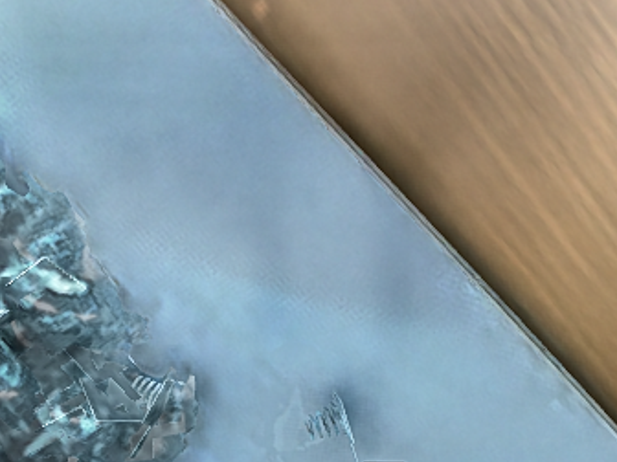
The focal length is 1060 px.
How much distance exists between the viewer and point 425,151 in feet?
0.649

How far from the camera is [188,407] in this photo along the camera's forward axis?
198 millimetres

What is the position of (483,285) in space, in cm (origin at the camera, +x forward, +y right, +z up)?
(19.6, 3.3, -1.0)

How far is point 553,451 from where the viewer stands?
19.8 centimetres

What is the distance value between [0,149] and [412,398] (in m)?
0.089

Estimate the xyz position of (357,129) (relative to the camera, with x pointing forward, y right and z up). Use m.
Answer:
(0.198, 0.009, 0.019)

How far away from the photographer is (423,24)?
0.194 meters

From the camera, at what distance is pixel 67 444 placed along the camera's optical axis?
196mm

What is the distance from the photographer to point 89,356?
19.8cm

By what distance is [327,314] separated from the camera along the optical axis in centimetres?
19.8

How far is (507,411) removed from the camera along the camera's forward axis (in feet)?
0.648

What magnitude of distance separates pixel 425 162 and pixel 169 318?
5.6 centimetres

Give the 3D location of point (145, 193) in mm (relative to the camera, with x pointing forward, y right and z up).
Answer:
(197, -30, 7)

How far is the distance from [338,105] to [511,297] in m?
0.049

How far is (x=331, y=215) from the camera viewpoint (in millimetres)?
194
